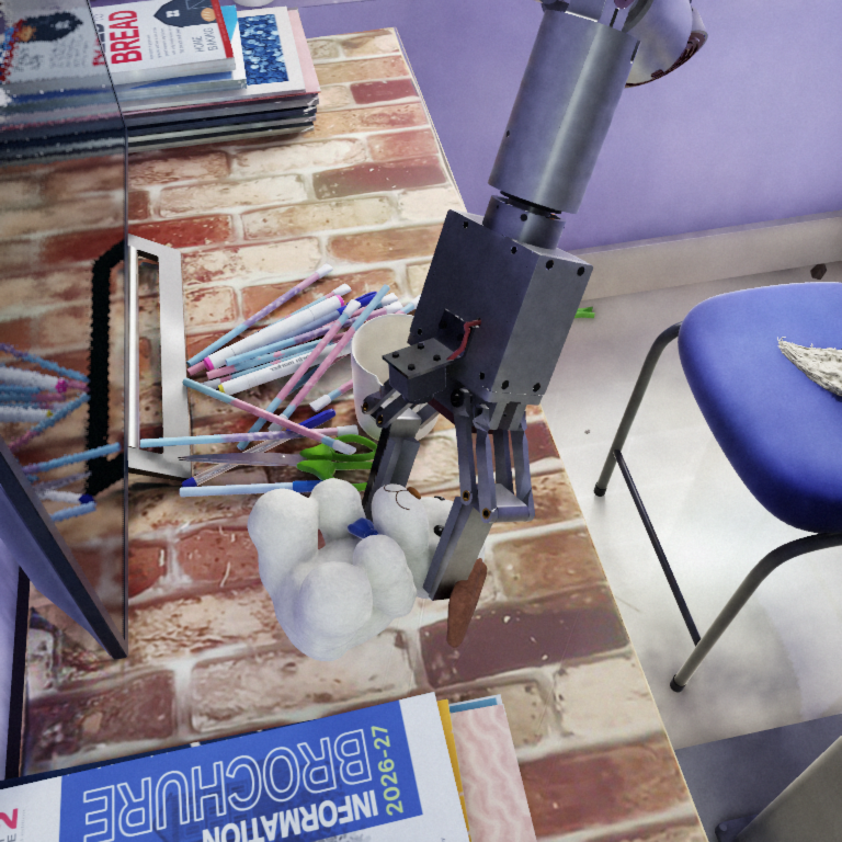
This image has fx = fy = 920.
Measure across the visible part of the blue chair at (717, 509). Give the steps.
True size ≈ 49.7 cm
Edges: (717, 295), (717, 641)
Apparent size = 641 − 295 = 346 px
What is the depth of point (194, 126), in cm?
106.2
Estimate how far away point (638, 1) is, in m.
0.526
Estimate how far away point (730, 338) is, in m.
1.278
